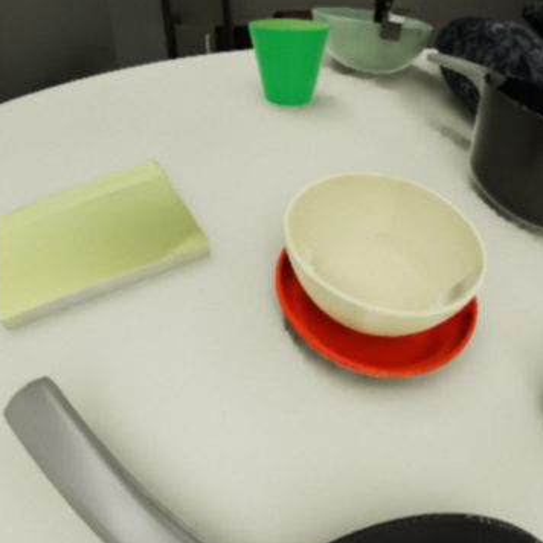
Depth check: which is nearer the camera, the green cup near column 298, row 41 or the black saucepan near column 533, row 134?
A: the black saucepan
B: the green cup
A: the black saucepan
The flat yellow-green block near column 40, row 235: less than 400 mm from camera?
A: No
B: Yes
B: Yes
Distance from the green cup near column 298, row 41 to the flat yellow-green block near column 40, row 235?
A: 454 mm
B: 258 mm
B: 258 mm
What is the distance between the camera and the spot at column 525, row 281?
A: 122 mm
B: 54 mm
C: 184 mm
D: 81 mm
C: 184 mm
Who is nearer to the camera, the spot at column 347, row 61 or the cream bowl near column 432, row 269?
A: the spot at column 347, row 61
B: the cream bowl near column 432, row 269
B: the cream bowl near column 432, row 269
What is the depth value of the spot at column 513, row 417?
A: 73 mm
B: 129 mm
B: 129 mm
